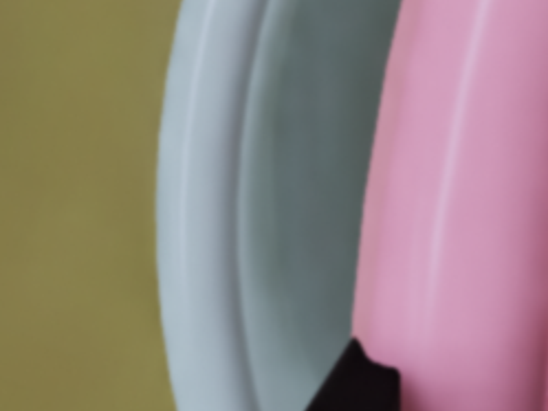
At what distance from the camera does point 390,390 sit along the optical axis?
88 mm

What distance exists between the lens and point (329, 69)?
0.333 m

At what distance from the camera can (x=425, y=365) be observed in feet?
0.298

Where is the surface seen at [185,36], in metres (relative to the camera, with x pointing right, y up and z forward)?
(-0.015, 0.030, 0.218)

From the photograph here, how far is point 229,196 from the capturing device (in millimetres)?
225

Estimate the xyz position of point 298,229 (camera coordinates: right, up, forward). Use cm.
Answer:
(0.7, -0.6, 33.0)

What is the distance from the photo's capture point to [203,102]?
0.717ft

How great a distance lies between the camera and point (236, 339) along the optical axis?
9.02 inches

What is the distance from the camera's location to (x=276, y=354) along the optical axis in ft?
0.897

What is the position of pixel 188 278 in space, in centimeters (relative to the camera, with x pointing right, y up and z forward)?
(-1.5, -1.3, 22.4)

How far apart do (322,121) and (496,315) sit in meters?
0.247

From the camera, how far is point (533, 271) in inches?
3.55

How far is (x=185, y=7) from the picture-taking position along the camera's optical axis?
0.716 feet
